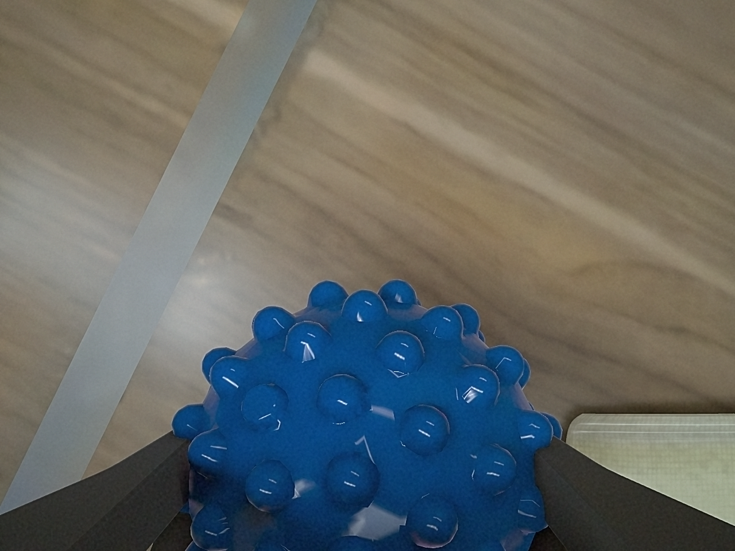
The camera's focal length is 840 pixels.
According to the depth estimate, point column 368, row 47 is twenty-five centimetres from the camera.
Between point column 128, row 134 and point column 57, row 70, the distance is three centimetres.
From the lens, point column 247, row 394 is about twelve centimetres away.
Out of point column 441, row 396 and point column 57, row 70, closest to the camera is point column 441, row 396.
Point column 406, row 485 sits eleven centimetres from the camera.
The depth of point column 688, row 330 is twenty-four centimetres.
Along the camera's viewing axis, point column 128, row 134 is twenty-five centimetres out.
